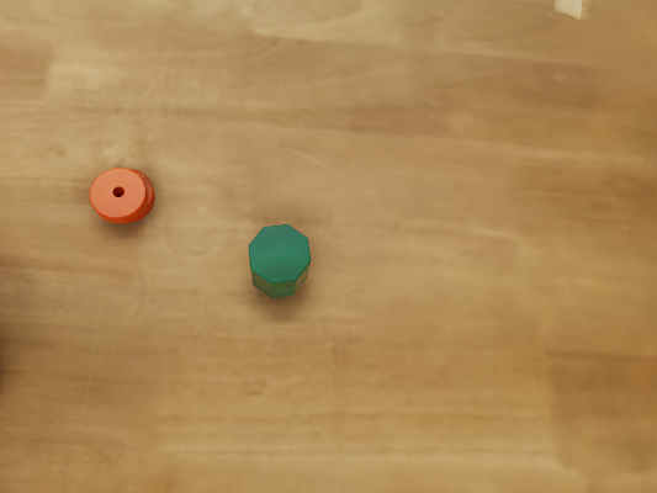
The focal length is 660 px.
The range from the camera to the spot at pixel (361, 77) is 499mm.
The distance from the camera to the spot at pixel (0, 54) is 478mm.
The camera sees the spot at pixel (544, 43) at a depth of 524mm.
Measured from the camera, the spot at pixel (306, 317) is 436mm away.
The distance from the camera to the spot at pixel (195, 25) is 501mm.
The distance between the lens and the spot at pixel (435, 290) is 450mm.
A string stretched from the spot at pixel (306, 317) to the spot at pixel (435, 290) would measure 91mm.
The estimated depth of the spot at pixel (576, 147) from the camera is 496mm.
